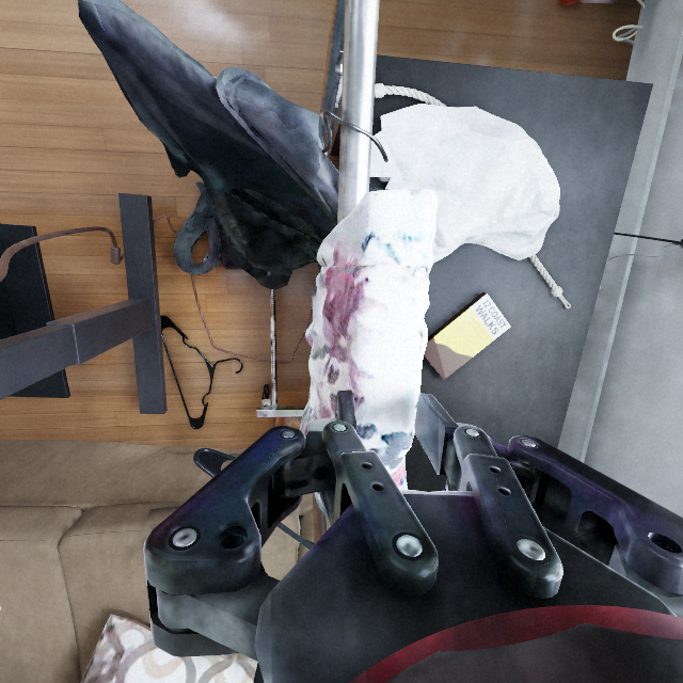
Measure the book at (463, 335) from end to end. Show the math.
Actual size ≈ 17.3 cm
Edges: (430, 362), (498, 308)
Size in the image = √((498 − 430)² + (362 − 308)²) = 87 px
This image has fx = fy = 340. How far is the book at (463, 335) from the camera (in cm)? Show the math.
Depth = focal length × actual size ÷ size in the image = 340 × 17.3 ÷ 87 = 67.6 cm
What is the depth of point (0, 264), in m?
0.452
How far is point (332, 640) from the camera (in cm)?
5.6
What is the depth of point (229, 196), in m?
0.848
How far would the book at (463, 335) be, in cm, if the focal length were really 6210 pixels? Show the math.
Depth = focal length × actual size ÷ size in the image = 6210 × 17.3 ÷ 87 = 1234.9 cm
